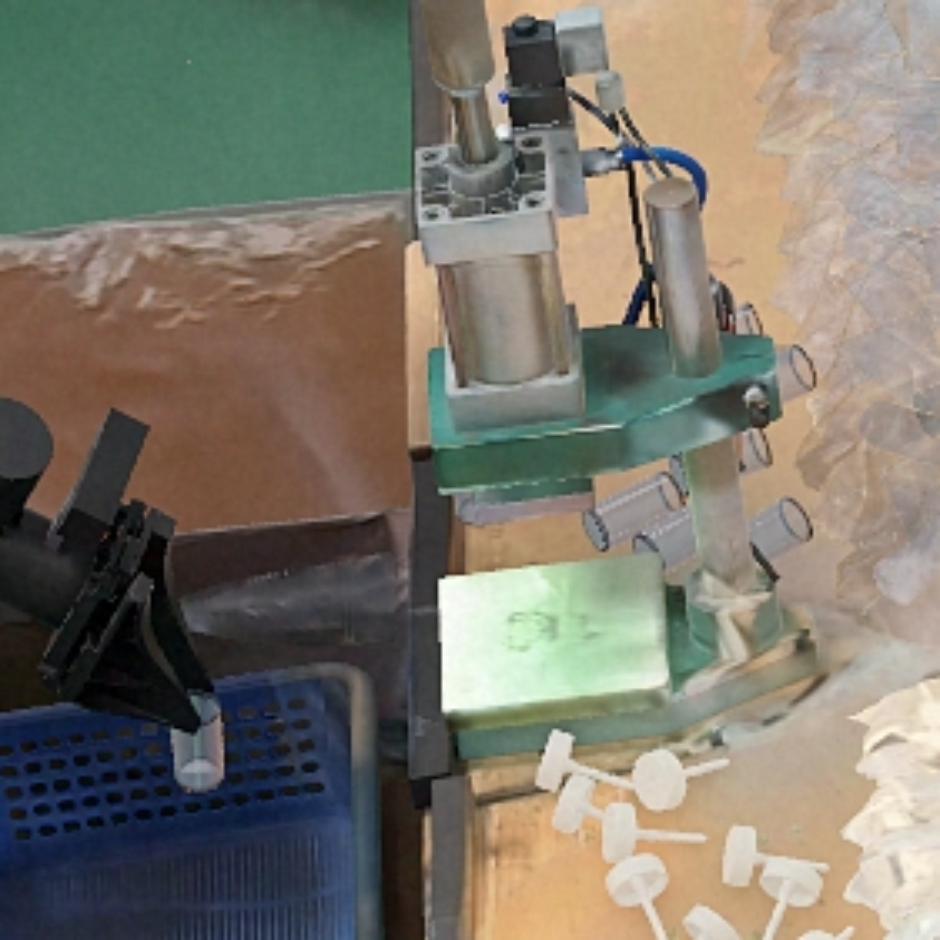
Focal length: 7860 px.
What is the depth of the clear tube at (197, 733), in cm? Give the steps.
Real size: about 5.9 cm
Edge pixels: (197, 693), (197, 792)
Apparent size = 792 - 693 = 99 px
Depth = focal length * real size / apparent size = 7860 * 5.9 / 99 = 468.4 cm
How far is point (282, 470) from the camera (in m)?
5.234
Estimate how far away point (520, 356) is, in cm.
438.9
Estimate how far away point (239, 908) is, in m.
4.786
